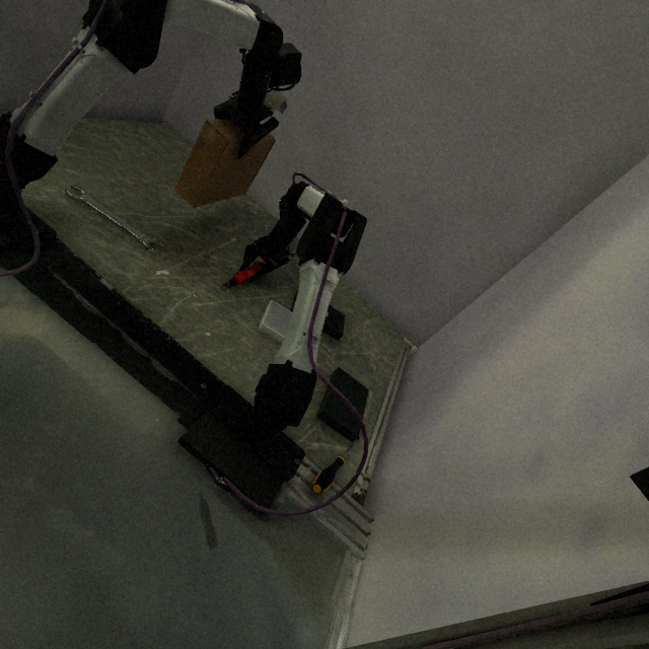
Query: camera distance: point (331, 316) less than the wrench @ (117, 220)? True or false?
Result: false
Query: camera distance: point (617, 242) less than the brown cardboard box @ (224, 170)? True or false?
Result: true
Query: camera distance: point (501, 617) less than point (372, 359)? True or false?
Result: true
Query: camera distance: point (477, 177) less than point (309, 306)? True or false?
Result: false
